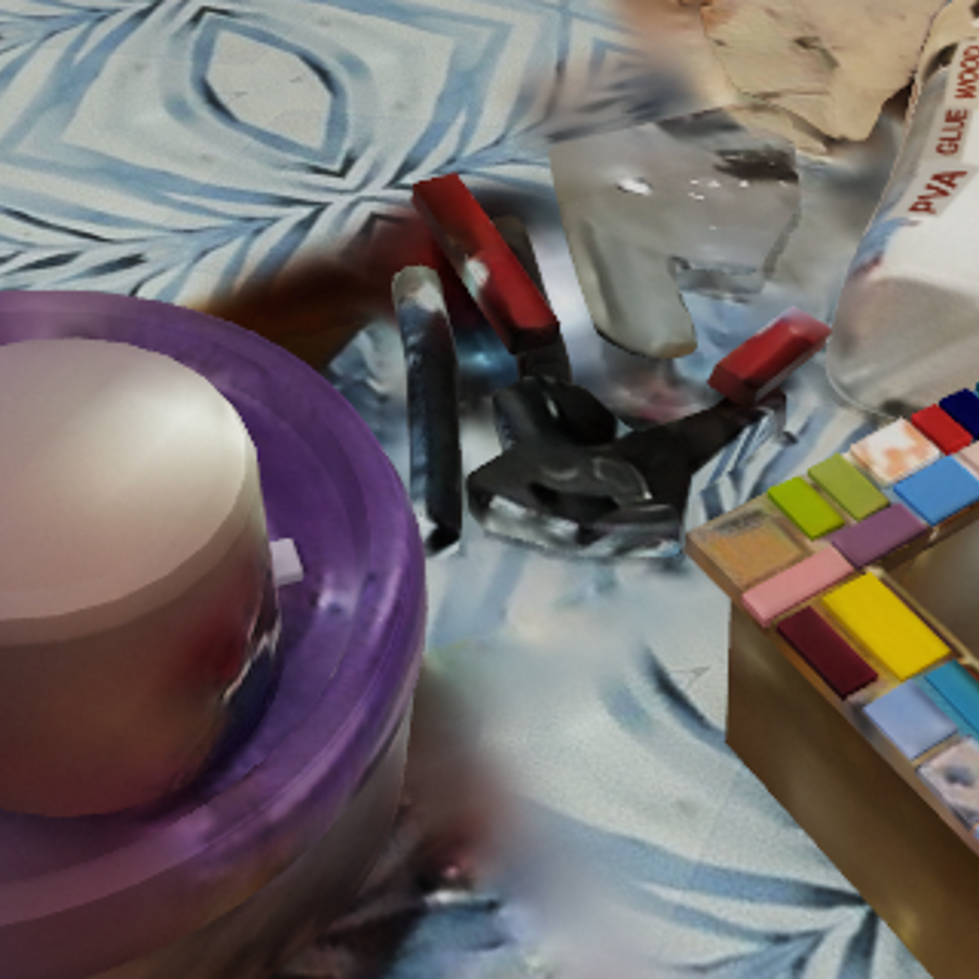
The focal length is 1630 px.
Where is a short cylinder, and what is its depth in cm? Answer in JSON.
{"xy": [59, 637], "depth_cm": 30.3}
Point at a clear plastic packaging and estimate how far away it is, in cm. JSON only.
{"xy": [726, 175], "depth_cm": 62.5}
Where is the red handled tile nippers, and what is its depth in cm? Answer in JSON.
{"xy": [607, 503], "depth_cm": 48.9}
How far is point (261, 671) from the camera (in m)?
0.35
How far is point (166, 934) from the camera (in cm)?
32.7
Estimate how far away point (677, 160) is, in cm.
62.9
